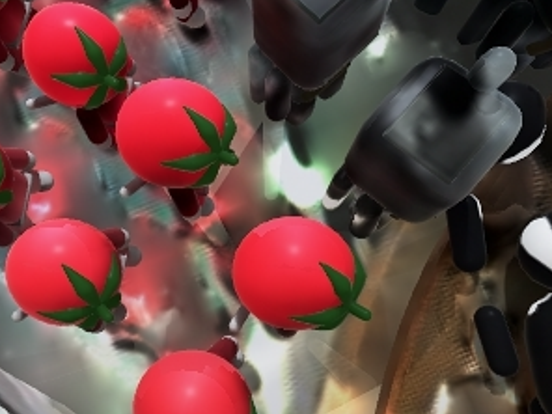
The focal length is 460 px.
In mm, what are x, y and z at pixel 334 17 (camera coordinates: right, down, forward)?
(10, -38, 101)

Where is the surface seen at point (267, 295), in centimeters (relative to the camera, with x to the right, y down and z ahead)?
(-0.3, 1.9, 9.4)

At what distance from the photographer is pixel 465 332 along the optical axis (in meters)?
0.125

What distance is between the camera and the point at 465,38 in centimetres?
15.6

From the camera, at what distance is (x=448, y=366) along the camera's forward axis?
4.85 inches

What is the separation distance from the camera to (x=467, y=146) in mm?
94

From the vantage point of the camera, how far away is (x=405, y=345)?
4.95 inches

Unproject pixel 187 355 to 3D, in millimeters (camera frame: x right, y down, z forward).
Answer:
(-21, 33, 95)

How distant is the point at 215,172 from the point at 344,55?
0.131 ft

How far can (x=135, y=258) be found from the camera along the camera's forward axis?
0.452ft

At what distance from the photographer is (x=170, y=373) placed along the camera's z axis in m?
0.090

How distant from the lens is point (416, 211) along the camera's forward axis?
4.07 inches

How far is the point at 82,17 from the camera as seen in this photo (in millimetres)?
107
